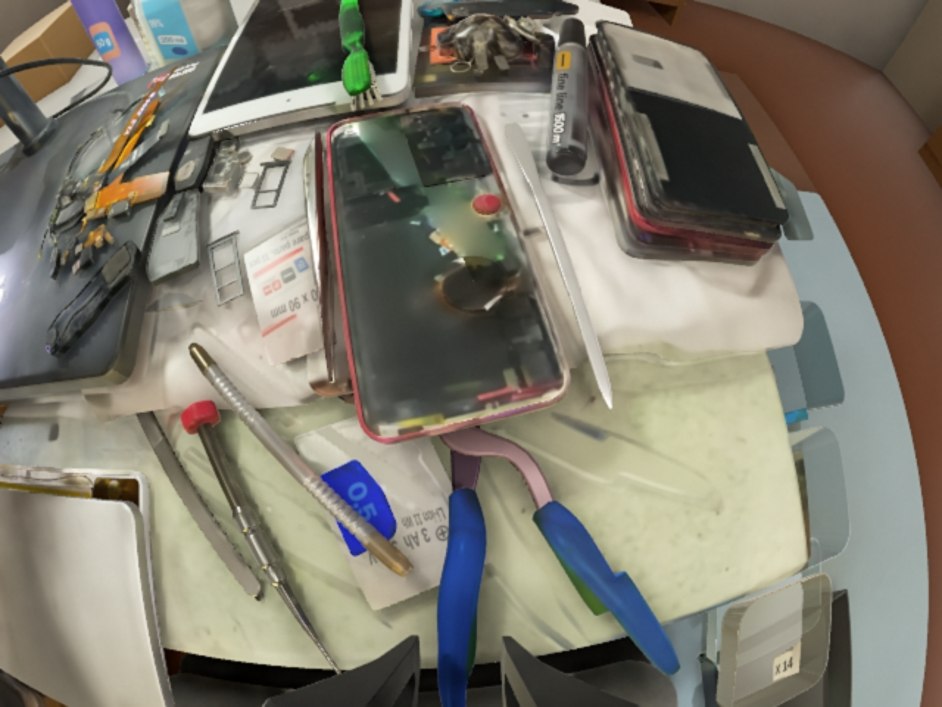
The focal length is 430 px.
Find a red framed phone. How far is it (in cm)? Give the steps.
Location: (464, 259)
Edges: (338, 288), (526, 246)
Apparent size = sqrt((526 - 338)^2 + (288 - 246)^2) = 193 px
Physical size ≈ 7.8 cm
Depth = focal length * physical size / apparent size = 430 * 7.8 / 193 = 17.4 cm
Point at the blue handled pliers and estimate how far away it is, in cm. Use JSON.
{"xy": [617, 592], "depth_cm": 14.1}
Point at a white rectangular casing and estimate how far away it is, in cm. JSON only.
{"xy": [55, 476], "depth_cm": 15.1}
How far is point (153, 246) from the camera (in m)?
0.170
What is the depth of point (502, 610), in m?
0.147
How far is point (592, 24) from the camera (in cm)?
25.6
